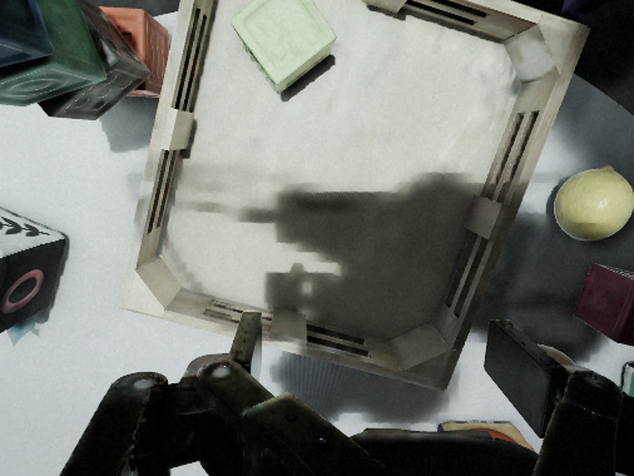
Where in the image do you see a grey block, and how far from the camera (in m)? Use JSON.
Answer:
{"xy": [122, 65], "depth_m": 0.221}

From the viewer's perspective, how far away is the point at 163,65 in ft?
0.986

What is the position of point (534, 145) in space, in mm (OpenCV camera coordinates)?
(158, -68, 292)

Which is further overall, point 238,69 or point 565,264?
point 565,264

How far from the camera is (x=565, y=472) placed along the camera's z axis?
0.074m

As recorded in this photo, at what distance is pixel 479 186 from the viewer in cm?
34.7

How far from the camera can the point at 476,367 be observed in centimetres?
39.5

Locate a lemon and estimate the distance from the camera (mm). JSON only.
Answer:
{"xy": [597, 199], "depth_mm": 309}

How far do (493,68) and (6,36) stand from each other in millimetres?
324

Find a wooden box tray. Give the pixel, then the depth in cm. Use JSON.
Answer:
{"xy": [343, 228], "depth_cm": 35.0}

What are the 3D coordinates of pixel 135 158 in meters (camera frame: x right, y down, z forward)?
(-0.155, -0.068, 0.329)

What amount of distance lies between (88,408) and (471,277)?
1.243ft

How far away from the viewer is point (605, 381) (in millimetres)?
111

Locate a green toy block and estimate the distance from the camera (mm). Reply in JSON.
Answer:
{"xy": [277, 38], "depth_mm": 261}

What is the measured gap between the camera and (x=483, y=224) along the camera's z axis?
321 mm

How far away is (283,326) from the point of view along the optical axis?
33.4 cm

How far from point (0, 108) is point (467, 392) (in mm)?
492

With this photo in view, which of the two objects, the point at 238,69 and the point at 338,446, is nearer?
the point at 338,446

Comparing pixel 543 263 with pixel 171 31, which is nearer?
pixel 171 31

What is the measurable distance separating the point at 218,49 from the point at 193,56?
2.7 centimetres

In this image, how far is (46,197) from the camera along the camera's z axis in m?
0.334
